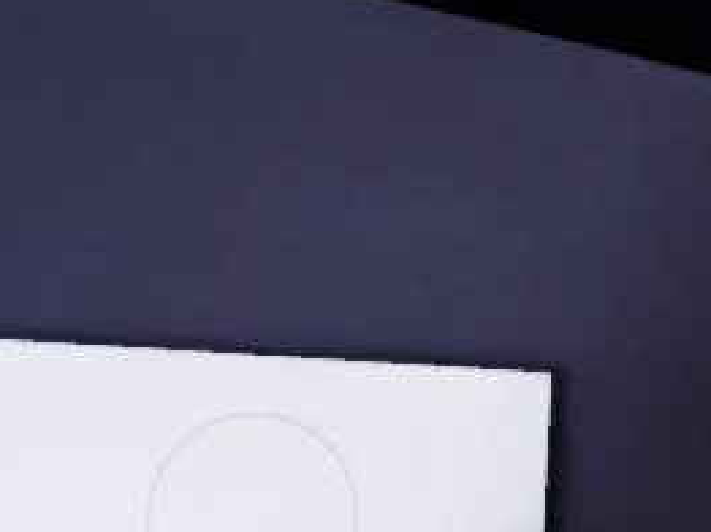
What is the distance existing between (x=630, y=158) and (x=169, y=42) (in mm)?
160

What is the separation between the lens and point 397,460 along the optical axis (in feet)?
0.601

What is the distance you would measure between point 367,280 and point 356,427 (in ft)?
0.160

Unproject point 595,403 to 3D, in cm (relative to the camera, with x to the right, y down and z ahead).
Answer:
(7.7, 4.3, 18.4)

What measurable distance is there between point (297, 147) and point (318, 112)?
14 millimetres

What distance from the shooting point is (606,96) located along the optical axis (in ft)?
0.709

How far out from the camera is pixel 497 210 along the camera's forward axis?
0.210 m

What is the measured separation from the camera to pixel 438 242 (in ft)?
0.688

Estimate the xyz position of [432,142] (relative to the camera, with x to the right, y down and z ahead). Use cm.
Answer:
(2.9, -3.9, 22.1)

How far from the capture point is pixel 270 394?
196mm

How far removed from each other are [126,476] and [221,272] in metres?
0.070

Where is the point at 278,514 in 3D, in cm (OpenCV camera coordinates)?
(-2.2, 7.5, 18.4)

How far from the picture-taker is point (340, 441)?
0.188 m

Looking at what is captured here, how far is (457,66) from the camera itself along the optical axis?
0.228 meters

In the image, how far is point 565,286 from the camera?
0.198 meters

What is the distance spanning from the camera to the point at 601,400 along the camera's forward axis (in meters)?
0.184
